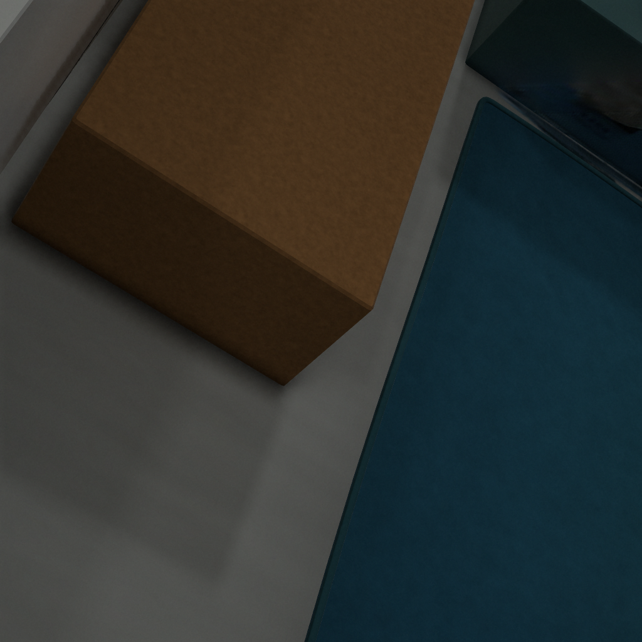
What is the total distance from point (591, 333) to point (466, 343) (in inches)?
3.74

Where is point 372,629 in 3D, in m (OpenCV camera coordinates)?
(0.022, 0.130, 0.495)

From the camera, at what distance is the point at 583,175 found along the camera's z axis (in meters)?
0.73

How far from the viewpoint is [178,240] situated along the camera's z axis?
0.48 m

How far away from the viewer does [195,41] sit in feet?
1.63

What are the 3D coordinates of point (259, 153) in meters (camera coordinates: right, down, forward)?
(-0.025, -0.069, 0.485)

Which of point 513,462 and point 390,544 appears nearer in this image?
point 390,544

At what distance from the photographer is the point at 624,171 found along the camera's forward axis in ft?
2.46

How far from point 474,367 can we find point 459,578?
0.12 m

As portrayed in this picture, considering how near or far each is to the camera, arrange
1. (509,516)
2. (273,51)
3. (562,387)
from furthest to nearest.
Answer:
(562,387) > (509,516) > (273,51)

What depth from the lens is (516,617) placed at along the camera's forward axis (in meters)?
0.54

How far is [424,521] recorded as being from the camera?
536 millimetres

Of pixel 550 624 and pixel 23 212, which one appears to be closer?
pixel 23 212

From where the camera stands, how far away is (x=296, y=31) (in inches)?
21.01

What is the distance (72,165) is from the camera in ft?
1.51

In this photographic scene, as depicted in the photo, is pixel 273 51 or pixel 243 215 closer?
pixel 243 215

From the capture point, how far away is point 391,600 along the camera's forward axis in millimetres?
507

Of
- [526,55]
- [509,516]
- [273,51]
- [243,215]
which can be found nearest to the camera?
[243,215]

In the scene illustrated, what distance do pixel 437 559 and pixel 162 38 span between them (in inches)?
10.12

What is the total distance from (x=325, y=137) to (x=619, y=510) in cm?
25.1

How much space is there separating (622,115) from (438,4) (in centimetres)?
17.3

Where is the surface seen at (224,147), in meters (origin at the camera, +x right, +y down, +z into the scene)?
(-0.039, -0.070, 0.477)

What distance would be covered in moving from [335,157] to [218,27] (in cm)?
7.5
